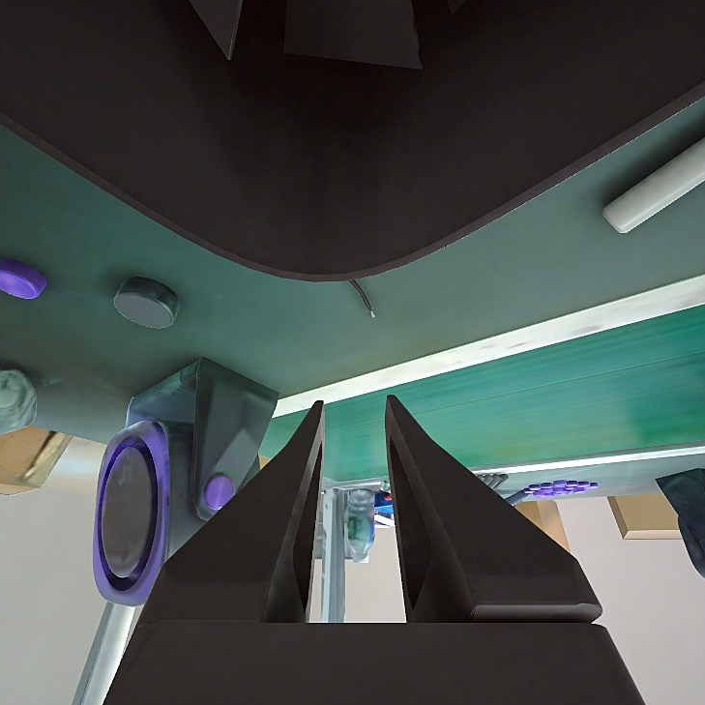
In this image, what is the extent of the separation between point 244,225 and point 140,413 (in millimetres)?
390

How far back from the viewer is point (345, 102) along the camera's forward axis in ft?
0.383

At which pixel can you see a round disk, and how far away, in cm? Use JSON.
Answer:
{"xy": [146, 297], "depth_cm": 21.4}

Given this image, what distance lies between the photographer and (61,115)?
0.061 meters

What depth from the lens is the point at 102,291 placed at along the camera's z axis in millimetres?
233

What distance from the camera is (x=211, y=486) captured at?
264 millimetres

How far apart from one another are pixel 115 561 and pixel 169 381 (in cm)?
16.1

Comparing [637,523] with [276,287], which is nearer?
[276,287]

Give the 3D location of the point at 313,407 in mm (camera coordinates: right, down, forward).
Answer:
(-14, 20, 114)

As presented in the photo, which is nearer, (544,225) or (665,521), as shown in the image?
(544,225)

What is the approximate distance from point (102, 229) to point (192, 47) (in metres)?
0.143

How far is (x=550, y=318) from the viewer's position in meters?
0.250

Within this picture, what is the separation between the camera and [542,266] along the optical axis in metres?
0.208

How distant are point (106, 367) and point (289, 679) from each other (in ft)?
1.226

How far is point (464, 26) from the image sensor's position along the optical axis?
9.6 cm

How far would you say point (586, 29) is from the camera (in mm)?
69

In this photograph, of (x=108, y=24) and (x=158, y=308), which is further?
(x=158, y=308)

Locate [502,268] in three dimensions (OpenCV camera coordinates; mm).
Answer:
(96, -54, 209)
